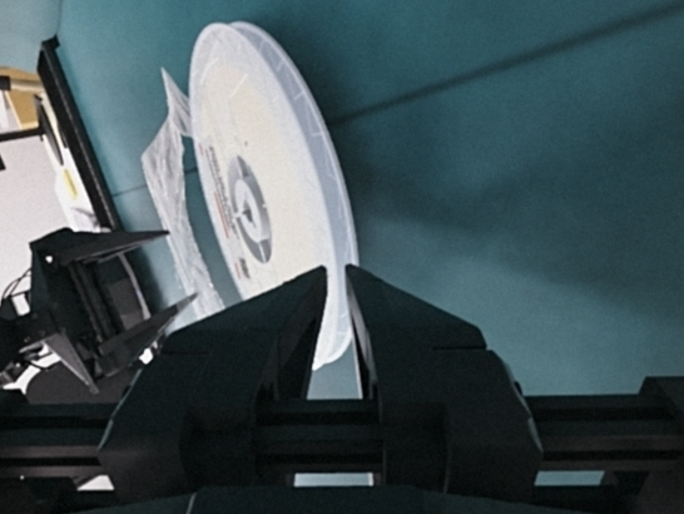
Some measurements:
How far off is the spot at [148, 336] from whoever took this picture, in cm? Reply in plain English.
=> In this image, the depth of the spot at [148, 336] is roughly 38.6 centimetres.
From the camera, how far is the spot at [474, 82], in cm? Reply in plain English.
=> Looking through the camera, the spot at [474, 82] is about 12.7 centimetres away.
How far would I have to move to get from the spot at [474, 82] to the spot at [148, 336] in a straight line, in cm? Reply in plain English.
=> Between the spot at [474, 82] and the spot at [148, 336], the distance is 36.1 centimetres.
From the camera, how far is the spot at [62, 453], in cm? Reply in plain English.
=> In this image, the depth of the spot at [62, 453] is roughly 8.0 centimetres.
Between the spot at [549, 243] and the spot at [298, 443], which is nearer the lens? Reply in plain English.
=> Between the spot at [549, 243] and the spot at [298, 443], the nearer to the camera turns out to be the spot at [298, 443].
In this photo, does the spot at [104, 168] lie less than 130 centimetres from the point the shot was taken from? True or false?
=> true
